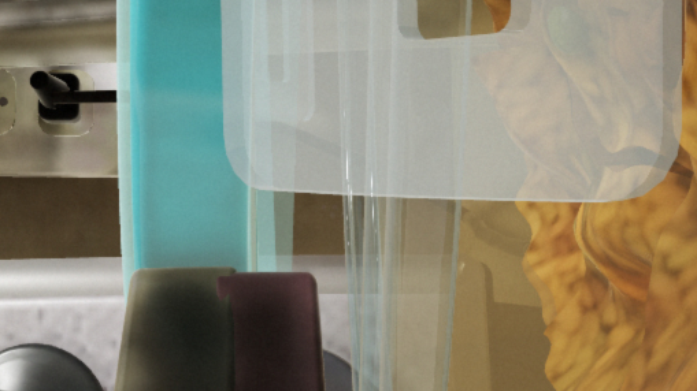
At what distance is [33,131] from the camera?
1.983 feet

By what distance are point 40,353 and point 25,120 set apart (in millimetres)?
336

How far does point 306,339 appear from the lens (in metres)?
0.08

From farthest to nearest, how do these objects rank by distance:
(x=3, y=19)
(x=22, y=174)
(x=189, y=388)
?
(x=22, y=174) > (x=3, y=19) > (x=189, y=388)

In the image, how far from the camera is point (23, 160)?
0.60 metres

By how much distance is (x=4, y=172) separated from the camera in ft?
1.97

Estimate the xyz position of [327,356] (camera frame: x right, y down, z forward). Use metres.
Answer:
(-0.005, 0.036, 0.283)

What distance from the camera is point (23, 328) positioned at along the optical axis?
0.29 meters

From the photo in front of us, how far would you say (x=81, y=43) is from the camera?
0.39 metres

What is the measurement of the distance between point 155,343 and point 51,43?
33.1cm

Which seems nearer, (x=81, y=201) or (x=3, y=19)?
(x=3, y=19)

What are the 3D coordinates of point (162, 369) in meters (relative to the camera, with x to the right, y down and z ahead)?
(-0.011, 0.011, 0.075)

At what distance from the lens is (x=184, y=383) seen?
0.244 feet

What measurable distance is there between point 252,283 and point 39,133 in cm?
54.4

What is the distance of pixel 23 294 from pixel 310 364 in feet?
0.76

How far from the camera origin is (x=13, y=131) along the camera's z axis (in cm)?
60.4

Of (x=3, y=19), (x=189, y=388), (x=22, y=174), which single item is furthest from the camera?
(x=22, y=174)

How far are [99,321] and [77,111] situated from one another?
12.41 inches

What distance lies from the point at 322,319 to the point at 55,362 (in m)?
0.06

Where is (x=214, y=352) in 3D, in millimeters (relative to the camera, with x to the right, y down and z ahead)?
(-8, 10, 76)

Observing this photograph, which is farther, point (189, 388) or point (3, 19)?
point (3, 19)

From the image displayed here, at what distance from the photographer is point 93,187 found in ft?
2.01
